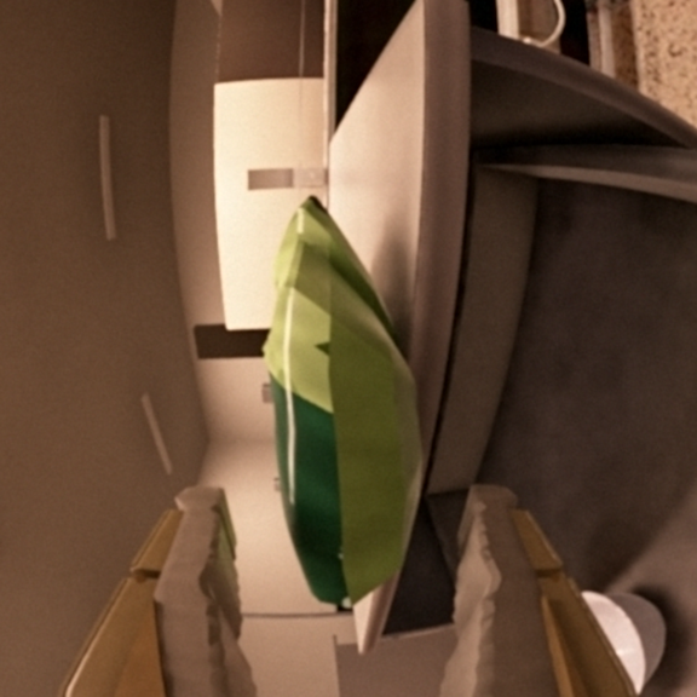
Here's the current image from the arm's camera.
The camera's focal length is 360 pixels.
Question: How far laterally do the gripper fingers have to travel to be aligned with point 632,597? Reply in plain English.
Answer: 228 millimetres to the right, more or less.

Question: Distance between end-effector fingertips and point 595,534? Reply in plain English.
Answer: Distance is 320 millimetres.

Question: How far should you strafe to line up with point 566,557? Reply in plain English.
Answer: Roughly 248 millimetres to the right.

Question: Give the along-axis distance from the fingertip plane to point 566,557. Reply in plain English.
Answer: 123 millimetres from the fingertips.

